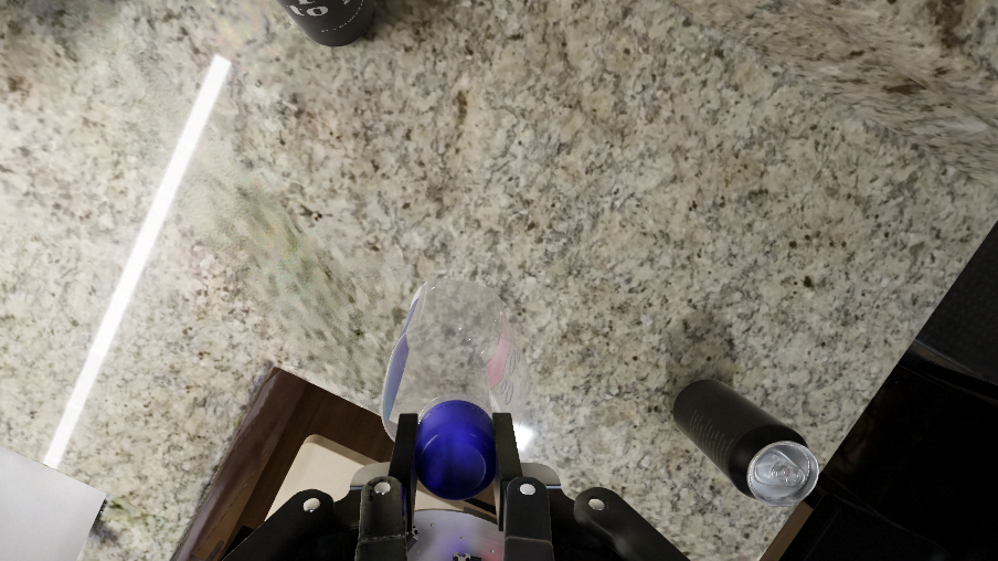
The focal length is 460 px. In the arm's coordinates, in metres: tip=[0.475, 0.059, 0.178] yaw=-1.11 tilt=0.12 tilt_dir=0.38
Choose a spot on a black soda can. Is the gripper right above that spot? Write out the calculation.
Black soda can: pixel (733, 425)
Where the gripper would land: (454, 327)
Error right in the image ≈ 0.231 m
Error up in the image ≈ -0.095 m
Image right, in the arm's axes = (cos(yaw), sin(yaw)) = (cos(-1.11), sin(-1.11)) = (0.445, -0.896)
Image up, in the arm's axes = (-sin(yaw), cos(yaw)) = (0.896, 0.445)
Move = error right × image right + error up × image up = 0.231 × (0.445, -0.896) + (-0.095) × (0.896, 0.445) = (0.018, -0.249) m
Target = tip + move = (0.475, 0.059) + (0.018, -0.249) = (0.493, -0.190) m
Length of the move = √(0.018² + (-0.249)²) = 0.250 m
Lined up (within 0.02 m)? 0.250 ≥ 0.02, so no
